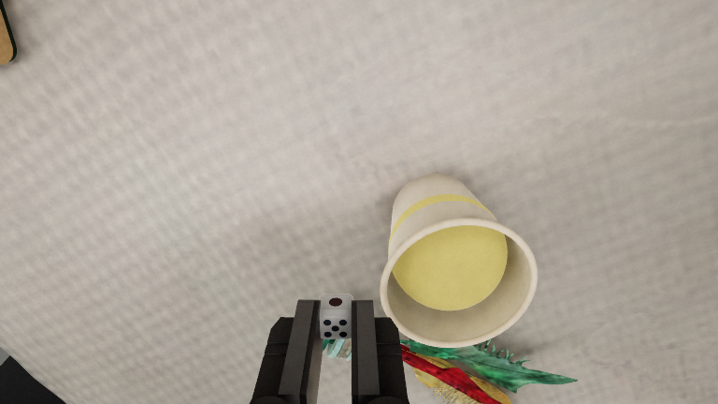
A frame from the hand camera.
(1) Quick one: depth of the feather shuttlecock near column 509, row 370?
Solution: About 29.6 cm from the camera.
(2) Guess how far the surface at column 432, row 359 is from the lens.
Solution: The camera is 30.9 cm from the surface at column 432, row 359.
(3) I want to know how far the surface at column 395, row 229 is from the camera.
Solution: About 22.6 cm from the camera.
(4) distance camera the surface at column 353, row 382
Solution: Estimated at 10.8 cm.
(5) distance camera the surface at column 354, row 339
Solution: Around 12.0 cm.
